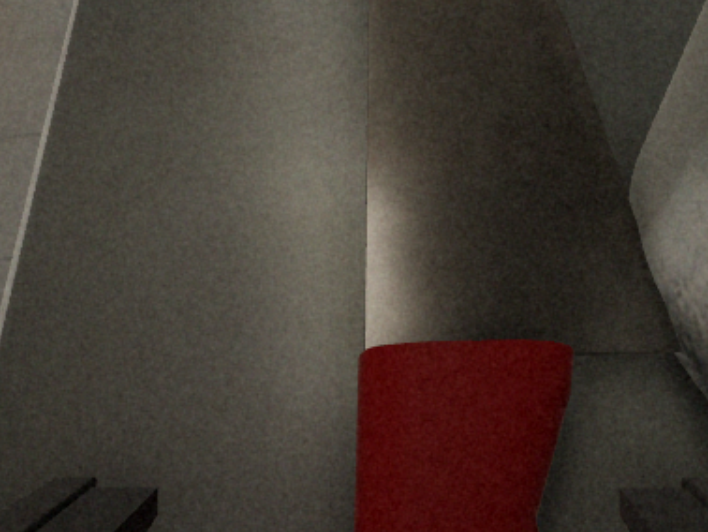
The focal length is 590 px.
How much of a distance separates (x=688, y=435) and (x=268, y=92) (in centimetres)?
11.4

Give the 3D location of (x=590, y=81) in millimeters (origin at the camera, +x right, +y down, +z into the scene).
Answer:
(60, -46, 138)

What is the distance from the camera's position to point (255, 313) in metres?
0.115

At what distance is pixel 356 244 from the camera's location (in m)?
0.120

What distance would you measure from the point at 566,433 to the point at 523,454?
2.4 centimetres

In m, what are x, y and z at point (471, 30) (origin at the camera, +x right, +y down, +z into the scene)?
(0.029, -0.058, 0.139)

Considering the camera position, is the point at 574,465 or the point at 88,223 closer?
the point at 574,465

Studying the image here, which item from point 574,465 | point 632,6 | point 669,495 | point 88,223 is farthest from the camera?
point 632,6

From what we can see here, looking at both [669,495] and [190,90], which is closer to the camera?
[669,495]

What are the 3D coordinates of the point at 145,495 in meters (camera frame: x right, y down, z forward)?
(-0.022, 0.025, 0.070)

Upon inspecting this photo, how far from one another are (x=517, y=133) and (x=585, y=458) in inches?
2.54

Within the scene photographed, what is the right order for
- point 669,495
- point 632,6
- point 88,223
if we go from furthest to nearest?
point 632,6 → point 88,223 → point 669,495

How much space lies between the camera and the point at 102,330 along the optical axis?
0.379 feet

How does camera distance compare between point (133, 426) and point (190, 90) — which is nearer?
point (133, 426)

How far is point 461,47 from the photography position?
0.446 feet

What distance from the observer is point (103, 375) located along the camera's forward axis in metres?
0.111

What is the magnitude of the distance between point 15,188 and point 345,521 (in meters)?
1.321

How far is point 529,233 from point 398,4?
7.5 centimetres

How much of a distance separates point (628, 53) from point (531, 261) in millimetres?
77

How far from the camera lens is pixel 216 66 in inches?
5.84

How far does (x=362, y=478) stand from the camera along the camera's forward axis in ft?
0.272

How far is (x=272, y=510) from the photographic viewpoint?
0.322 ft

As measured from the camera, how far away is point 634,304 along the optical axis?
99 millimetres
